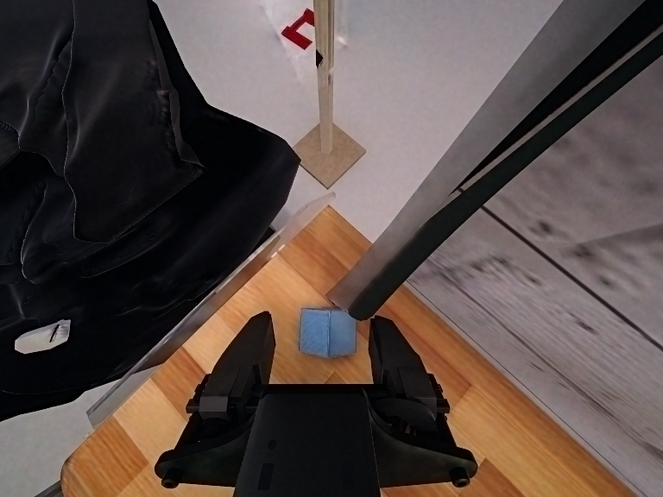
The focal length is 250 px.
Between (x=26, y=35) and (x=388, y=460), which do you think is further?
(x=26, y=35)

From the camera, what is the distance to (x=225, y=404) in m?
0.087

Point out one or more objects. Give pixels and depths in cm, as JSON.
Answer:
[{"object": "blue block", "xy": [335, 324], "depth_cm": 15.9}]

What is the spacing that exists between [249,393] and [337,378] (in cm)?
8.6

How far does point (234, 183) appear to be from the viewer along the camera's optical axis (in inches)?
13.39

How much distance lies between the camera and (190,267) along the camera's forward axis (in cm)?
36.6

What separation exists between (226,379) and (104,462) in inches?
5.88

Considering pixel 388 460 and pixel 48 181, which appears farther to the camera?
pixel 48 181

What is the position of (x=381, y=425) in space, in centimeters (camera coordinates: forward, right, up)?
(7.0, 1.4, -5.0)

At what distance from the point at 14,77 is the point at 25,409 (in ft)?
1.054

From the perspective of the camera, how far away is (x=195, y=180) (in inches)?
10.97

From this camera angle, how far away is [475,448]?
159 millimetres

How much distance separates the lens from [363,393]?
0.217 ft

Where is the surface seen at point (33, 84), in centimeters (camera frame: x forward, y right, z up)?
(21.2, -25.5, 14.0)

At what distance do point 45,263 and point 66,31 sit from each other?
0.750 feet

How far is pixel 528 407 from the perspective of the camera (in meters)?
0.164

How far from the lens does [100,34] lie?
22.1 cm

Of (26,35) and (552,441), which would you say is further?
(26,35)
